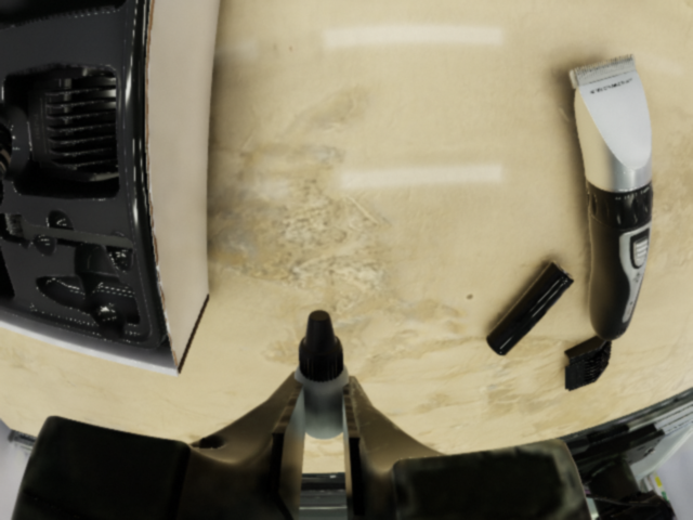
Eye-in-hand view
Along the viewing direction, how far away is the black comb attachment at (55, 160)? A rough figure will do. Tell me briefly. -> 4 inches from the camera.
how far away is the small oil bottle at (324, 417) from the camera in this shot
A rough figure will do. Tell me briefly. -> Maybe 5 inches.
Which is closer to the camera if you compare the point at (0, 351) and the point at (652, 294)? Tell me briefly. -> The point at (652, 294) is nearer.
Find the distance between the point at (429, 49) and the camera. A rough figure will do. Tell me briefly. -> Roughly 5 inches from the viewpoint.
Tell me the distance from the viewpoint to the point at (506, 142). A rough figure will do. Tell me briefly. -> About 6 inches.
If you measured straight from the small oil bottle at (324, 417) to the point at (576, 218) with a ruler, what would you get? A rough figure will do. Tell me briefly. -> That's roughly 7 inches.
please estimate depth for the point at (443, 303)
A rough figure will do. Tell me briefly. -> Approximately 8 inches.
